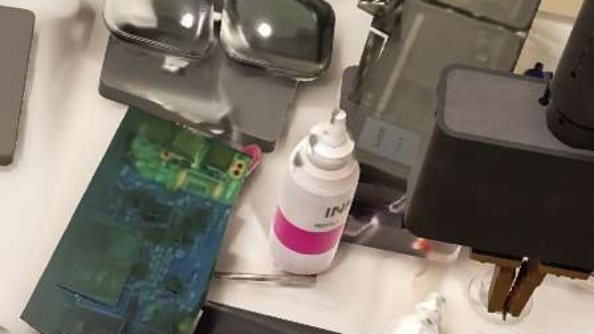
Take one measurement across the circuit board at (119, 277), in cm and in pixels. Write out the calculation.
Actual span ≈ 8.8 cm
Endpoints: (57, 245), (196, 317)
Span in the image = √((196 - 57)² + (317 - 245)²) = 157 px
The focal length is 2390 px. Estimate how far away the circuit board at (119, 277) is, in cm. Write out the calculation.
Distance from the camera = focal length × actual span / span in the image = 2390 × 8.8 / 157 = 134.0 cm
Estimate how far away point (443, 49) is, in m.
1.412
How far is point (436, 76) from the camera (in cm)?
139.9
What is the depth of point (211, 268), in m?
1.337
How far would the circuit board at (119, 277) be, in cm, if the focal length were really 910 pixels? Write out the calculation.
Distance from the camera = focal length × actual span / span in the image = 910 × 8.8 / 157 = 51.0 cm
